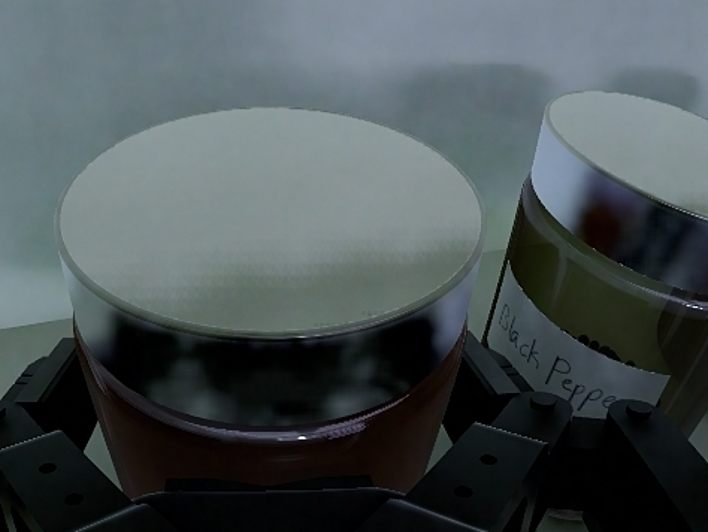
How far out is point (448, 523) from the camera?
64mm

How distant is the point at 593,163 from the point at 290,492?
3.74 inches

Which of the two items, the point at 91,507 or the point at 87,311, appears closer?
the point at 91,507

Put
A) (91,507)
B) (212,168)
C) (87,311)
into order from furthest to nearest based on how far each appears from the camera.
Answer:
(212,168), (87,311), (91,507)

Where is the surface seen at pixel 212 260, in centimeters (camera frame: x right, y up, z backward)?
(-2.1, 0.1, -8.8)

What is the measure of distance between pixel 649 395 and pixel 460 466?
8.7 cm

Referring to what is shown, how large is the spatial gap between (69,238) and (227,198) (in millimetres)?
28

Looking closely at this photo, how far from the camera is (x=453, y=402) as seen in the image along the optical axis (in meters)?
0.137

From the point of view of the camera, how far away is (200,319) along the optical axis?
0.078 metres

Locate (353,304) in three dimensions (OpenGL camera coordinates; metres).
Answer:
(0.000, -0.005, -0.083)

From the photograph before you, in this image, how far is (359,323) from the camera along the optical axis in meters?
0.080

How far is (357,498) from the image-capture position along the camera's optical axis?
0.268ft

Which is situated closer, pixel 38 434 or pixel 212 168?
pixel 38 434

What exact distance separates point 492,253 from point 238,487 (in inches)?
9.36

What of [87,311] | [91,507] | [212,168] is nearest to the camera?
[91,507]

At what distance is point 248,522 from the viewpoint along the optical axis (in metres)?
0.075

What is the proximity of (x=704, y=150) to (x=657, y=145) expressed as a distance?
17mm

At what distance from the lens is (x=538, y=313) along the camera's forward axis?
153 millimetres

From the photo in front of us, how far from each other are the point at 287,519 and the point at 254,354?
23mm

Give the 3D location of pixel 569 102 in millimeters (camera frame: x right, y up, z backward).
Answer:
(61, 46, -160)

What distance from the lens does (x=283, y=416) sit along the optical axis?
86 mm

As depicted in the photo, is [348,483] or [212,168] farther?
[212,168]

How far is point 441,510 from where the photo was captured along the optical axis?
70 mm
